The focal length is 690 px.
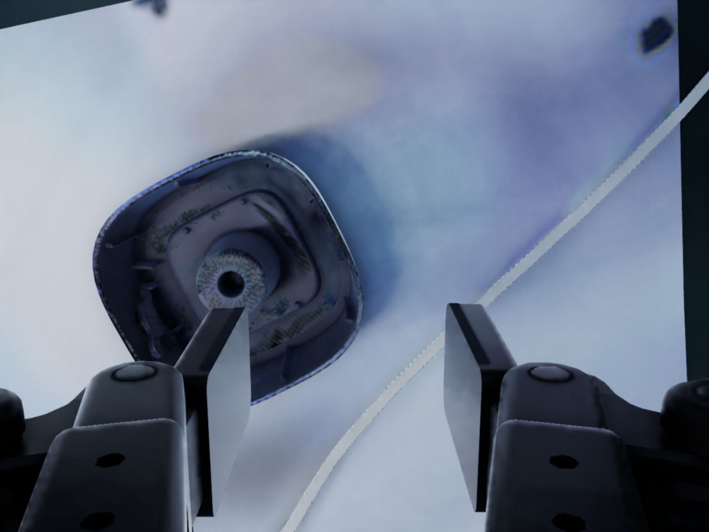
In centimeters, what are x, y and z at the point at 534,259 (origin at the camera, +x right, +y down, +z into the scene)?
(7.2, -0.3, 27.5)

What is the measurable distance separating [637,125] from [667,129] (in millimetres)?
11

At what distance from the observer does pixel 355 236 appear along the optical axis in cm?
27.3

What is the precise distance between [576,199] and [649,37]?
0.07 meters

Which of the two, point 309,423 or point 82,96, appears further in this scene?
point 309,423

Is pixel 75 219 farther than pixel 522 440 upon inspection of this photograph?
Yes

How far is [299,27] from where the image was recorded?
25.9 cm

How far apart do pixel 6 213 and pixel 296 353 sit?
12.4 centimetres

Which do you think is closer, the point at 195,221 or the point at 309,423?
the point at 195,221

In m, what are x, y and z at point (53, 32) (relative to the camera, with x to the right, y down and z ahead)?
(-0.111, -0.086, 0.256)

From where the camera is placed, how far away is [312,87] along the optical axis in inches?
10.36

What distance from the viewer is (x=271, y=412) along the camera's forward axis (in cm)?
28.4

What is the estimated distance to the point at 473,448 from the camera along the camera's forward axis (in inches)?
3.98

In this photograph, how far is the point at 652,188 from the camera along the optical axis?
274 millimetres

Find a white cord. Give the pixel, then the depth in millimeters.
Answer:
(663, 133), 268 millimeters

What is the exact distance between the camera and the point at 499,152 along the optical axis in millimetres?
270

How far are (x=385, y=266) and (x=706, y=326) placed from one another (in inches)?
5.33

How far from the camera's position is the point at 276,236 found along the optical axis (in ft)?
0.87
